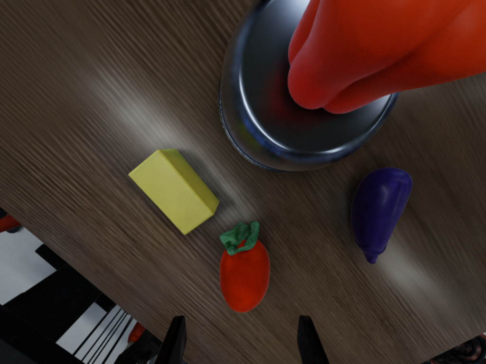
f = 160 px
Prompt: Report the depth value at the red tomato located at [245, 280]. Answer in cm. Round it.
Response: around 11cm

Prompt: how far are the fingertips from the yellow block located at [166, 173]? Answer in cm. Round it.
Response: around 11cm

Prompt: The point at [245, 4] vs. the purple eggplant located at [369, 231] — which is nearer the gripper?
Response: the purple eggplant located at [369, 231]

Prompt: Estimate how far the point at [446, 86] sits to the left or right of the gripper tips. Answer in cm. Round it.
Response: 16cm right

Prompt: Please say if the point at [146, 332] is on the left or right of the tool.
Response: left

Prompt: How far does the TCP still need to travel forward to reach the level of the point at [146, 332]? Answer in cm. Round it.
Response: around 10cm

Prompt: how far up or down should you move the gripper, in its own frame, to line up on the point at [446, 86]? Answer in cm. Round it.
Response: 16cm up

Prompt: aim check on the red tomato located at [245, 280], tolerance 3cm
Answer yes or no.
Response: yes

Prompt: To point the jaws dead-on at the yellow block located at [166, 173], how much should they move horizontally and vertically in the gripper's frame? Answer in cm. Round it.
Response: 5cm left / 9cm up

